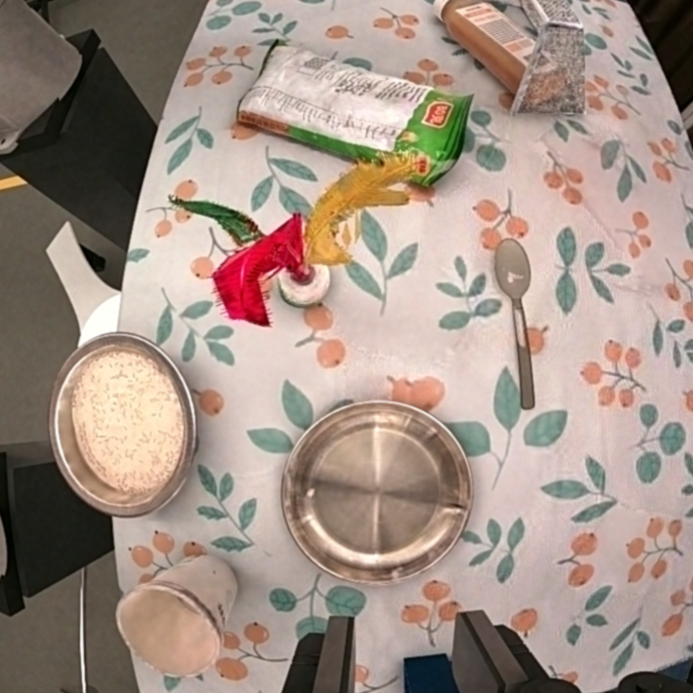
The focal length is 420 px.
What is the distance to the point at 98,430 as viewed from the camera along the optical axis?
27.9cm

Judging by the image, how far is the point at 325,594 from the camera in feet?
0.923

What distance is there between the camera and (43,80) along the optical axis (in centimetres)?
30.2

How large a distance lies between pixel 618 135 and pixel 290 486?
1.509 ft

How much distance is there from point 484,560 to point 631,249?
303mm

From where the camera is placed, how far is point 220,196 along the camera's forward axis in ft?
1.071

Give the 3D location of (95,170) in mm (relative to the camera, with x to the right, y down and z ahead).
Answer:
(-328, -231, 442)

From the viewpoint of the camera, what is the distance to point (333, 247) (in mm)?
218

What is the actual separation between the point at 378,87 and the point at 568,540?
1.367 feet

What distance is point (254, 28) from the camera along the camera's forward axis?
356mm

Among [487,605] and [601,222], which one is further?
[601,222]

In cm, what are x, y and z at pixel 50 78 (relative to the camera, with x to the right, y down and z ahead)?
(-32.6, -29.6, 30.8)

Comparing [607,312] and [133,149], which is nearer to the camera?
[607,312]

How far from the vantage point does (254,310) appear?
115mm

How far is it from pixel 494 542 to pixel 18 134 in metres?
0.624

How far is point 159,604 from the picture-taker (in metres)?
0.247
